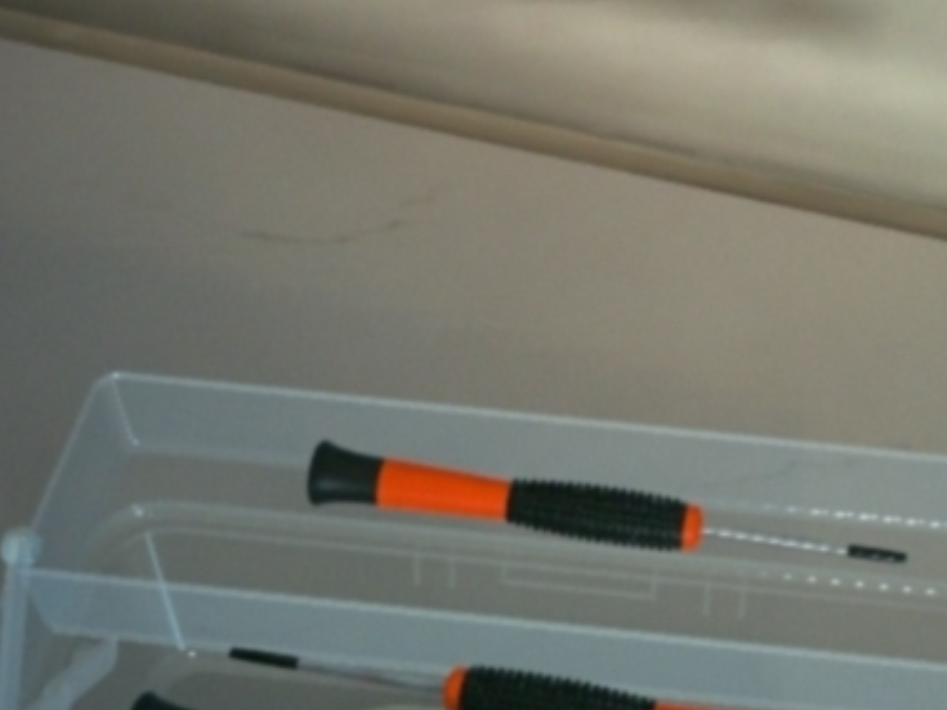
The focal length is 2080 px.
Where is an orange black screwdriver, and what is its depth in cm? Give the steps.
Pixel: (387, 487)
Edges: (309, 470), (896, 550)
Size in the image = √((896 − 309)² + (550 − 470)²) = 592 px
Physical size ≈ 14.3 cm
Distance from the camera = focal length × physical size ÷ size in the image = 2080 × 14.3 ÷ 592 = 50.2 cm
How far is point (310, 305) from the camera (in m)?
0.72
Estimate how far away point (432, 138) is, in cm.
78.5
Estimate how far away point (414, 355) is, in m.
0.70
